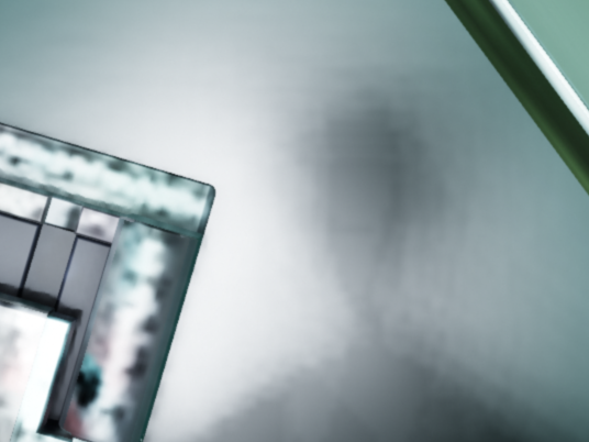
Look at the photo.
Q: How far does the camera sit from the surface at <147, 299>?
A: 0.135 m.
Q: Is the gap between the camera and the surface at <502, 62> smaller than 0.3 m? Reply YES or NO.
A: YES.
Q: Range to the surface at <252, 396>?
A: 0.154 m.
